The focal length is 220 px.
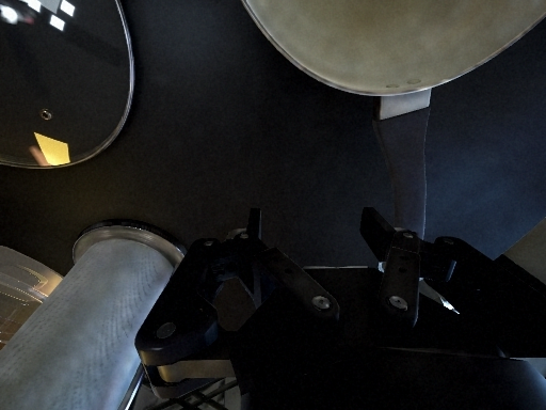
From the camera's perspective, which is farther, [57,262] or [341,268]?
[57,262]

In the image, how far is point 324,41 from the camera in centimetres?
21.0

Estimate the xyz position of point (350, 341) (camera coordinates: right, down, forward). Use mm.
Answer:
(23, 41, 68)

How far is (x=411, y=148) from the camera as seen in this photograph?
8.34 inches

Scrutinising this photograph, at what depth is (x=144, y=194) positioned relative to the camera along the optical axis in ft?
0.970

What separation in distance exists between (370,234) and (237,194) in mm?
196

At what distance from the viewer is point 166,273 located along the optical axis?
335 mm

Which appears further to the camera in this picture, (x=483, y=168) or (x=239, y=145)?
(x=483, y=168)

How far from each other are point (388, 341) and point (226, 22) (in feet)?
0.846

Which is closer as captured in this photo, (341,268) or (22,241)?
(341,268)

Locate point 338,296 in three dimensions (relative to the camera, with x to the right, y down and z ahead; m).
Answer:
(0.024, 0.034, 0.083)

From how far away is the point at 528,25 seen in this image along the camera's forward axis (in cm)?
16.1

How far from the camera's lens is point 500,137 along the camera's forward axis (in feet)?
0.940

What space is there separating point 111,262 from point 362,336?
1.052 feet

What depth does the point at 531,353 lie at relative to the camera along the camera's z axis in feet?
0.233

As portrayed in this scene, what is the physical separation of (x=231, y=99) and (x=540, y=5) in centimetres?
24.9

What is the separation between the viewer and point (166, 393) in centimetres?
7.3

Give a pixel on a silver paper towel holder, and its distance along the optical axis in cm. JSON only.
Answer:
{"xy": [174, 253], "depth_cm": 34.1}
